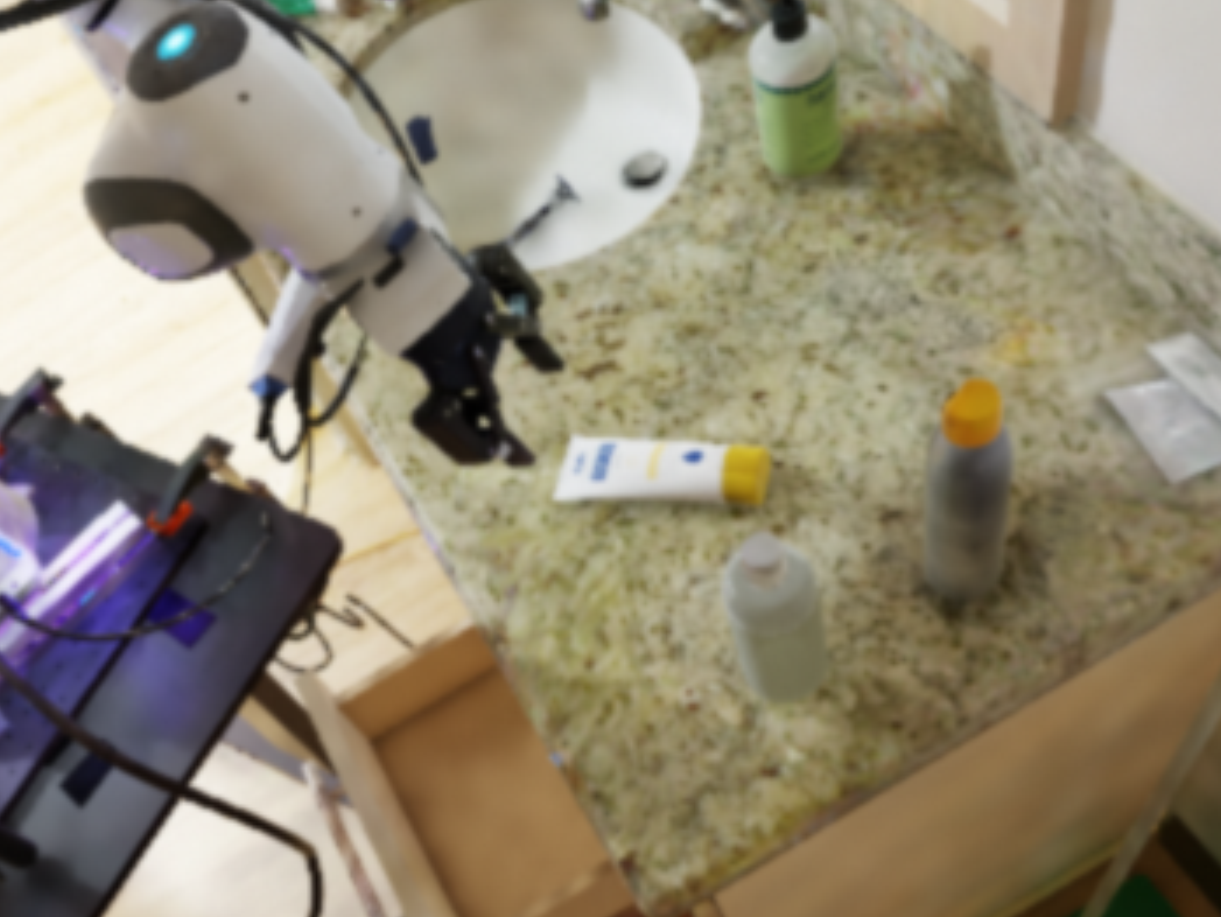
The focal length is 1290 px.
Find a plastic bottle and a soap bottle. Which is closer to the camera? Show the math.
Plastic bottle: at (795, 656), depth ≈ 81.7 cm
Soap bottle: at (802, 57), depth ≈ 99.1 cm
Compare the depths: 81.7 < 99.1
Closer: plastic bottle
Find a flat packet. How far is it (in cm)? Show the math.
Pixel: (1173, 432)
Edges: (1145, 447), (1203, 405)
Span in pixels = √((1203 − 1145)² + (447 − 405)²) = 72 px
Actual span ≈ 5.1 cm
Distance from the camera = focal length × actual span / span in pixels = 1290 × 5.1 / 72 = 91.4 cm
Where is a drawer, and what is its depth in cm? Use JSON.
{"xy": [484, 796], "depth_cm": 106.2}
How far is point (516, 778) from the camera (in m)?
1.06
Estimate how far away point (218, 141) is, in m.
0.66
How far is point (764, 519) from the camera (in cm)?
95.1
